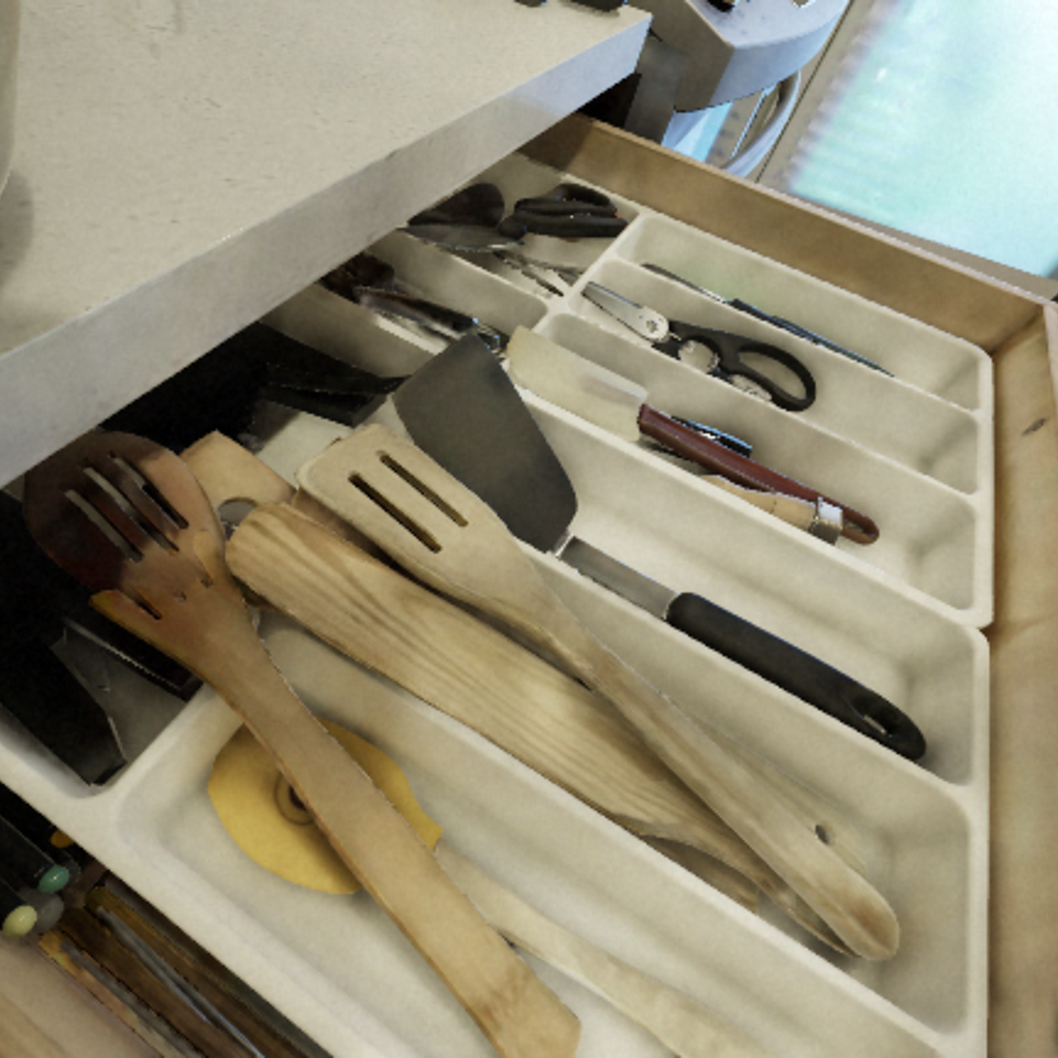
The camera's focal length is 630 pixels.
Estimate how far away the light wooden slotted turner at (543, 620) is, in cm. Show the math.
Actual span ≈ 29.2 cm
Opposite edges: (333, 445), (896, 916)
Span in pixels = √((896 - 333)² + (916 - 445)²) = 734 px
Depth = focal length × actual span / span in pixels = 630 × 29.2 / 734 = 25.1 cm
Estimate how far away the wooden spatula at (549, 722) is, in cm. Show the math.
Actual span ≈ 24.1 cm
Opposite edges: (239, 526), (758, 855)
Span in pixels = √((758 - 239)² + (855 - 526)²) = 614 px
Depth = focal length × actual span / span in pixels = 630 × 24.1 / 614 = 24.7 cm
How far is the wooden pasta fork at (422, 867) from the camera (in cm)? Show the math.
Actual span ≈ 20.9 cm
Opposite edges: (177, 597), (579, 1040)
Span in pixels = √((579 - 177)² + (1040 - 597)²) = 598 px
Depth = focal length × actual span / span in pixels = 630 × 20.9 / 598 = 22.0 cm
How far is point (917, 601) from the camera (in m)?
0.305
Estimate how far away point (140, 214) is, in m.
0.207
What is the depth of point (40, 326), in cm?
16.7
